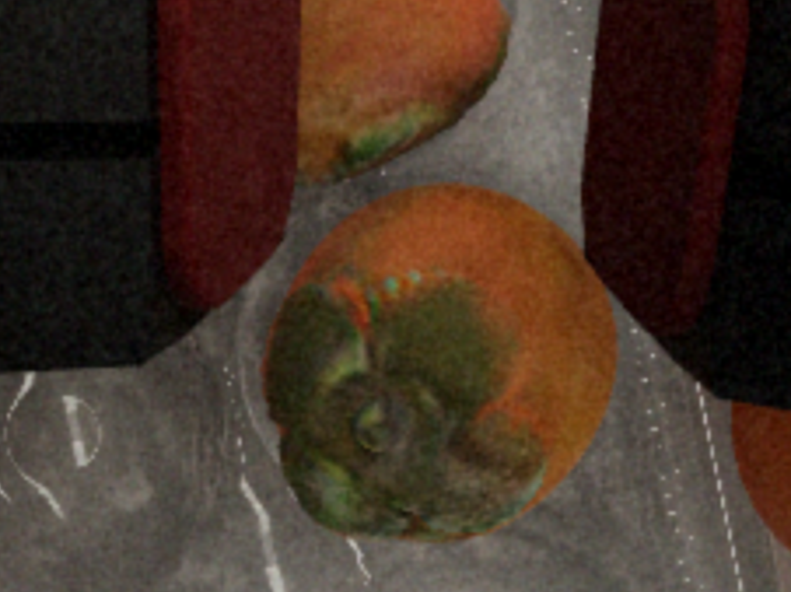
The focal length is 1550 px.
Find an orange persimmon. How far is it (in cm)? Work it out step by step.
Pixel: (435, 425)
Endpoints: (266, 406), (615, 318)
Size in the image = √((615 − 266)² + (406 − 318)²) = 360 px
Physical size ≈ 4.1 cm
Distance = focal length × physical size / size in the image = 1550 × 4.1 / 360 = 17.7 cm
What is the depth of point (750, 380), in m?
0.13
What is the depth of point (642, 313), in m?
0.14
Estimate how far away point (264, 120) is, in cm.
13.8
